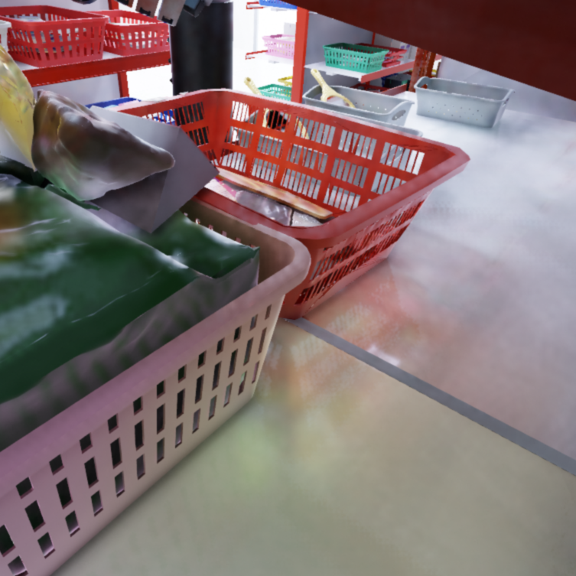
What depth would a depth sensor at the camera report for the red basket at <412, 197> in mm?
390 mm
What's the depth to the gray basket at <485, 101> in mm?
943 mm
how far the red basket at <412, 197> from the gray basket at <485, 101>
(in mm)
695 mm
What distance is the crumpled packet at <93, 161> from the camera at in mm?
268 mm
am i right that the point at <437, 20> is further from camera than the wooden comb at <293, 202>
no
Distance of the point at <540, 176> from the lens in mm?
765 mm
